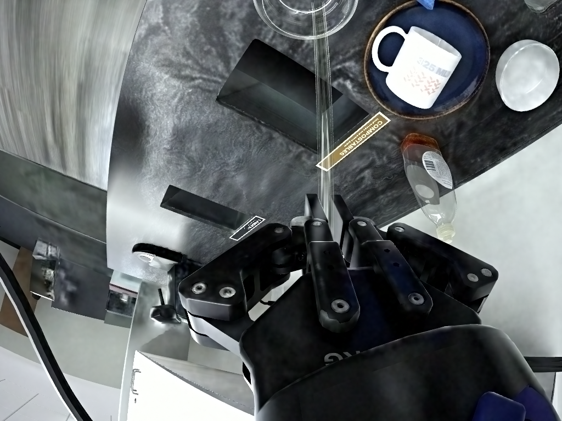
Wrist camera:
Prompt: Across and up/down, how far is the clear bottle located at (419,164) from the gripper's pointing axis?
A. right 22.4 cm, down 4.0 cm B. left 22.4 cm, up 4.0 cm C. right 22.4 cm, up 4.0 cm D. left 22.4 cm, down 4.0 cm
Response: A

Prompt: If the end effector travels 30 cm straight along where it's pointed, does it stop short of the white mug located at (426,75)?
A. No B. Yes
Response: A

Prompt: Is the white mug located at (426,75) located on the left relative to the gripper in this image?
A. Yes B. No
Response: B

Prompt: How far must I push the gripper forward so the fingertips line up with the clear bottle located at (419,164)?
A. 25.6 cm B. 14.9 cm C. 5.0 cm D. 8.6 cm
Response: A

